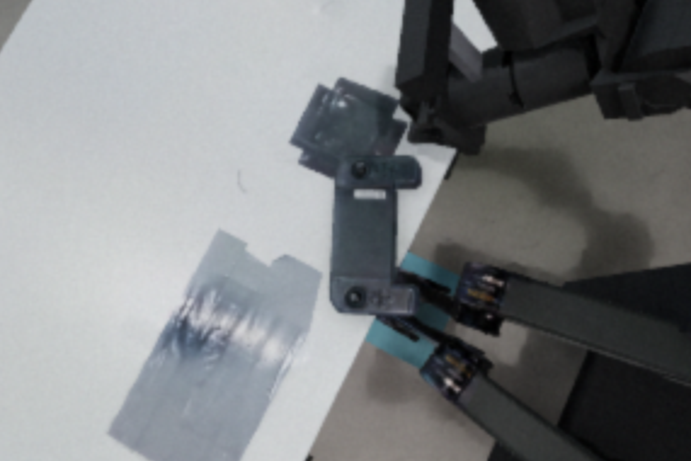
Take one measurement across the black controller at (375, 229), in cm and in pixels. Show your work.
Actual size ~ 21.7 cm
Edges: (373, 315), (377, 155)
Size in pixels = sqrt((377 - 373)**2 + (315 - 155)**2) = 160 px
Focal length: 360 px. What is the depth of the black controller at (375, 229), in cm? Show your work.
Distance from the camera = focal length * actual size / size in pixels = 360 * 21.7 / 160 = 48.8 cm
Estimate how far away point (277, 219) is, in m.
0.529
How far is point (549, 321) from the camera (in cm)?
67.0
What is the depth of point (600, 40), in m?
0.217
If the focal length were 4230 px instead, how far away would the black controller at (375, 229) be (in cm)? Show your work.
Distance from the camera = focal length * actual size / size in pixels = 4230 * 21.7 / 160 = 573.7 cm
